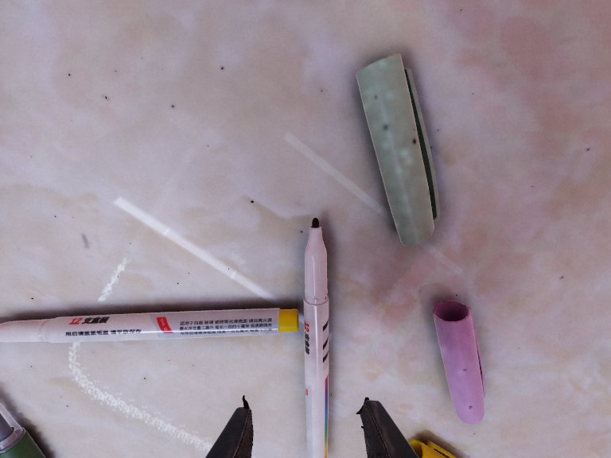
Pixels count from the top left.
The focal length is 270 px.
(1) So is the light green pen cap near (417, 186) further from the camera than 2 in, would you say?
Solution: Yes.
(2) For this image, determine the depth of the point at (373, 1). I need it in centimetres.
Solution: 7.9 cm.
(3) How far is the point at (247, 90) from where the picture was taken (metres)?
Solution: 0.087 m.
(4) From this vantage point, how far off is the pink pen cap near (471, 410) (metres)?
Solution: 0.113 m.
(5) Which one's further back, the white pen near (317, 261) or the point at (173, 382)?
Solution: The point at (173, 382).
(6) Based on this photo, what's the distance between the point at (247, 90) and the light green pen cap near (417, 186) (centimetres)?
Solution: 6.2 cm.
